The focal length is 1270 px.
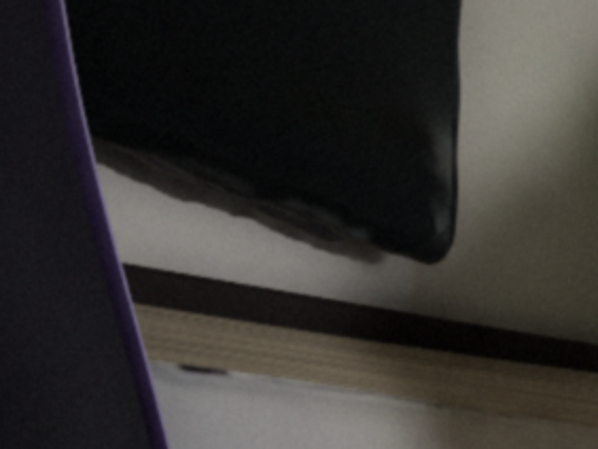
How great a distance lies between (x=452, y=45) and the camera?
249 mm

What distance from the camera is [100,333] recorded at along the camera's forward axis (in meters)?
0.15

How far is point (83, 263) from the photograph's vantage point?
0.15 metres

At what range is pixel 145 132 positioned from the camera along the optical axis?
20.4 cm

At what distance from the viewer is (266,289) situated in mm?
231

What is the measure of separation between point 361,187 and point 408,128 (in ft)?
0.06

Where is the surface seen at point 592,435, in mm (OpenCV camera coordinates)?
(62, 45, 264)

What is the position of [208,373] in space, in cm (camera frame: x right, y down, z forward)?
(-1.4, 2.3, 19.8)

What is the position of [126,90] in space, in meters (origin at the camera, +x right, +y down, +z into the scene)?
(-0.026, -0.020, 0.202)

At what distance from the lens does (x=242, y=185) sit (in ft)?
0.71

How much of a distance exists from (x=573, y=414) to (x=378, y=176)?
0.07 meters

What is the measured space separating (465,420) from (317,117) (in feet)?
0.21

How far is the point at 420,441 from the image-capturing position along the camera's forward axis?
0.23 meters

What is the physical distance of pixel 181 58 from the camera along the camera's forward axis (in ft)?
0.69

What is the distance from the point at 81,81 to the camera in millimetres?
198
